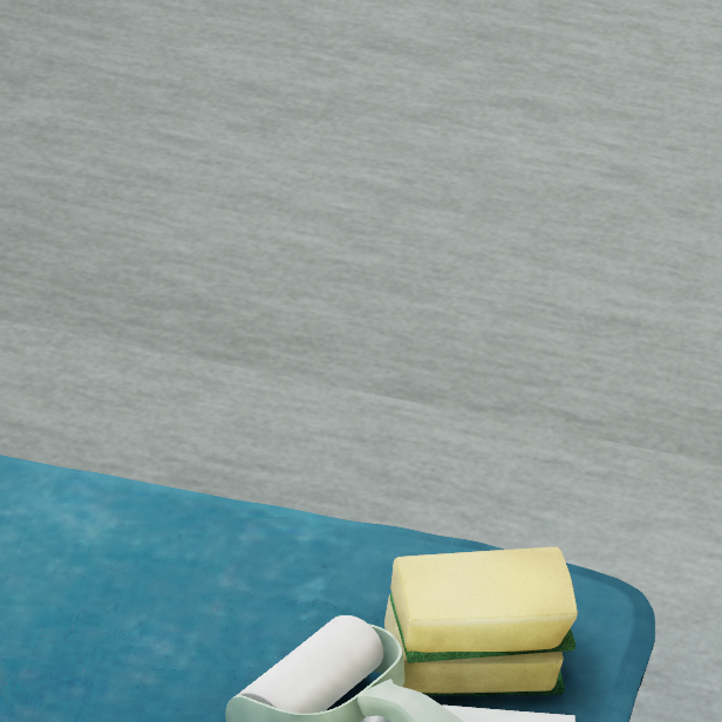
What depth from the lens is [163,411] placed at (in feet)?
14.493

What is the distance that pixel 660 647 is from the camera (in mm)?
4170

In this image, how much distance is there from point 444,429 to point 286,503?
20.4 cm

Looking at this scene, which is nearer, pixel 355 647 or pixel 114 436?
pixel 355 647

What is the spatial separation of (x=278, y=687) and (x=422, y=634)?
101 mm

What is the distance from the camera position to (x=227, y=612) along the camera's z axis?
2.922 metres

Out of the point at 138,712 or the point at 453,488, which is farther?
the point at 453,488

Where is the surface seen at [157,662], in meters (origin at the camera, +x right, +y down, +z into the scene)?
(-0.129, 0.191, 2.875)

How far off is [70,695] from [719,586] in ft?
4.928

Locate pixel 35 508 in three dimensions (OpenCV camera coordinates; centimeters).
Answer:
(-21.5, 9.7, 299.9)

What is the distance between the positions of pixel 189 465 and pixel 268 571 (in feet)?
4.566

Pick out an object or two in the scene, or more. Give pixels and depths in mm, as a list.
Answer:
- yellow sponge (436, 591): 2853 mm
- lint roller (344, 644): 2837 mm

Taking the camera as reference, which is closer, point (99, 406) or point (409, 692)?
point (409, 692)

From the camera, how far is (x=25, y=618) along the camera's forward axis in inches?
114.27

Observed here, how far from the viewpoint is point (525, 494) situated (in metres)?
4.350

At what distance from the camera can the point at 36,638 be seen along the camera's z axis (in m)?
2.887

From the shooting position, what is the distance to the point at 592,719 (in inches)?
112.61

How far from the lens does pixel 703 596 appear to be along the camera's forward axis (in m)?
4.239
